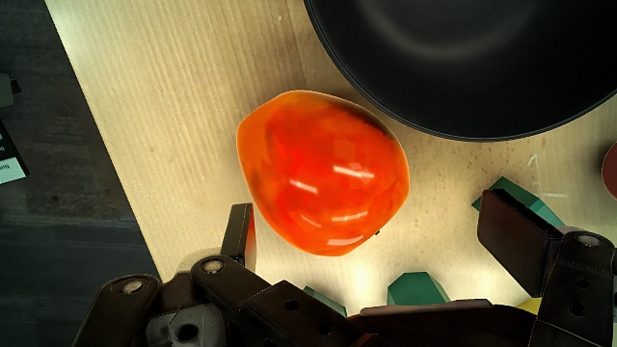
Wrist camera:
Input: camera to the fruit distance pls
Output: 0.174 m
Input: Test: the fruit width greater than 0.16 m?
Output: no
